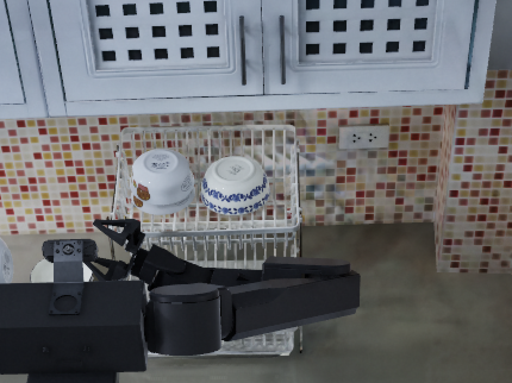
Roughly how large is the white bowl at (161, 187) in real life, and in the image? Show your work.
Real size ≈ 13.7 cm
Opposite edges: (130, 176), (194, 176)
Size in pixels = 194 - 130 = 64 px
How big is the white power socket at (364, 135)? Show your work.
Real size ≈ 11.8 cm
Opposite edges: (339, 137), (389, 135)
Size in pixels = √((389 - 339)² + (137 - 135)²) = 50 px
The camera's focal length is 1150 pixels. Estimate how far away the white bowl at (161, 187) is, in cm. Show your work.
Distance = focal length · real size / size in pixels = 1150 · 13.7 / 64 = 246.2 cm
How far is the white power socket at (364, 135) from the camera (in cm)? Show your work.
Distance = focal length · real size / size in pixels = 1150 · 11.8 / 50 = 271.4 cm
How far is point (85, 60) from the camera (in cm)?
225.9
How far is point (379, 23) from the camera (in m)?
2.197
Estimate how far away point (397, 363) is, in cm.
261.3
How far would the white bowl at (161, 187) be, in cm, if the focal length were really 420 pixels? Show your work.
Distance = focal length · real size / size in pixels = 420 · 13.7 / 64 = 89.9 cm
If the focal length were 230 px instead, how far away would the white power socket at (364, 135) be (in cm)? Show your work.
Distance = focal length · real size / size in pixels = 230 · 11.8 / 50 = 54.3 cm
